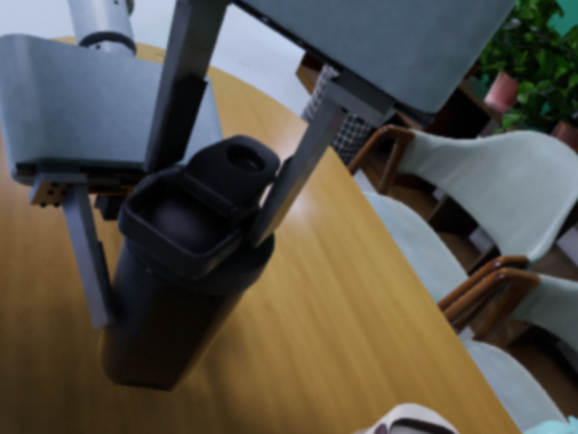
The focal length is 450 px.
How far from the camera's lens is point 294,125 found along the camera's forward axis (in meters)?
0.983

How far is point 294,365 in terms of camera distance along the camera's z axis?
475mm

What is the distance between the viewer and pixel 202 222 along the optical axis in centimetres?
24.0

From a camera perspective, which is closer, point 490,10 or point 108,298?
point 490,10

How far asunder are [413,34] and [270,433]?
14.15 inches

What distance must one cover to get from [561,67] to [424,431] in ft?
5.387

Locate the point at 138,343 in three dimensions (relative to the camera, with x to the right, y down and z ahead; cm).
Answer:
(-9.6, 8.3, 27.9)

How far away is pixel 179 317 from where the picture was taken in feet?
0.878

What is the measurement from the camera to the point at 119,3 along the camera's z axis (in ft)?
1.182

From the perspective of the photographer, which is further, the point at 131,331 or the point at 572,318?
the point at 572,318

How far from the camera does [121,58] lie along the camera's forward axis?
0.336 metres

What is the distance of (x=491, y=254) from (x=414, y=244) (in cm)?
81.2

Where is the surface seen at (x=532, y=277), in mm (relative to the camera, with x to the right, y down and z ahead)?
(470, 124, 855)

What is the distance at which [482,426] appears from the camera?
1.727ft

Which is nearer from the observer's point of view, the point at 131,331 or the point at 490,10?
the point at 490,10

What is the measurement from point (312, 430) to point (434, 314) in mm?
324

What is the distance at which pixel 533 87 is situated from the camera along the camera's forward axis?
5.515ft
